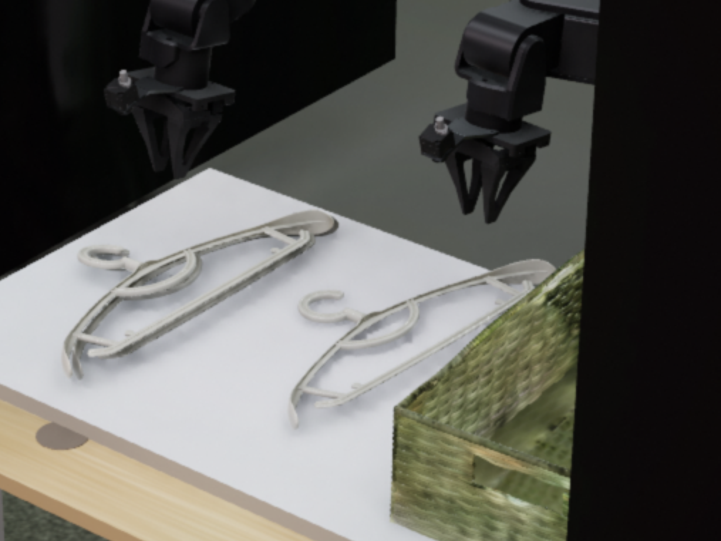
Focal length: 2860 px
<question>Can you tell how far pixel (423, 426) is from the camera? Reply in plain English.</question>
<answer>Pixel (423, 426) lies at roughly 2.6 m from the camera.</answer>
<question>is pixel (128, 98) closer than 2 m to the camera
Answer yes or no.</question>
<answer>no</answer>
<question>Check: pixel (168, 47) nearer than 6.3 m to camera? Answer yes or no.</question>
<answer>yes</answer>
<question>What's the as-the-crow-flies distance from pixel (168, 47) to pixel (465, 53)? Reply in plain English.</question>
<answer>Measured point to point, pixel (168, 47) and pixel (465, 53) are 0.3 m apart.</answer>
